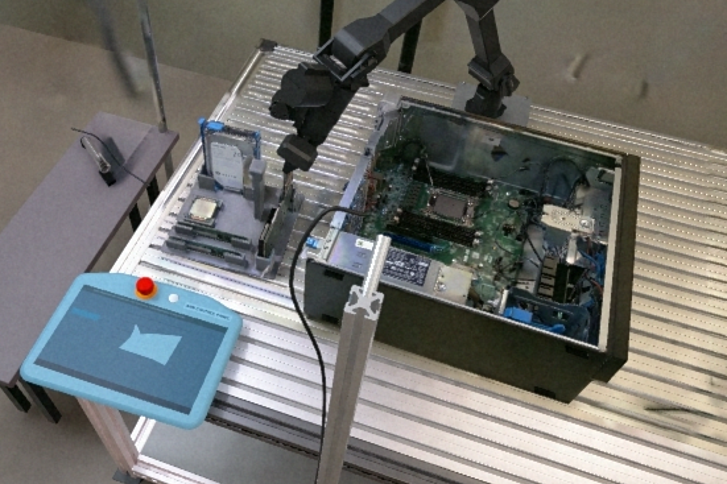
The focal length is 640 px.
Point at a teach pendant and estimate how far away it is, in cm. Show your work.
Location: (131, 317)
Endpoints: (50, 317), (223, 371)
Apparent span = sqrt((223 - 50)^2 + (371 - 317)^2) = 181 px
Actual span ≈ 29.9 cm
Depth = focal length * actual span / apparent span = 640 * 29.9 / 181 = 105.7 cm
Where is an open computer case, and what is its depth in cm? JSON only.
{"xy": [446, 227], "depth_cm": 118.9}
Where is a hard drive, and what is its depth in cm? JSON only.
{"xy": [230, 151], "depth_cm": 116.4}
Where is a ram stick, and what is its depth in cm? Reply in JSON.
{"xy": [221, 234], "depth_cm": 116.3}
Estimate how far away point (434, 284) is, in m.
0.94
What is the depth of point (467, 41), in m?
2.03
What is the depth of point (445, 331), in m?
0.98
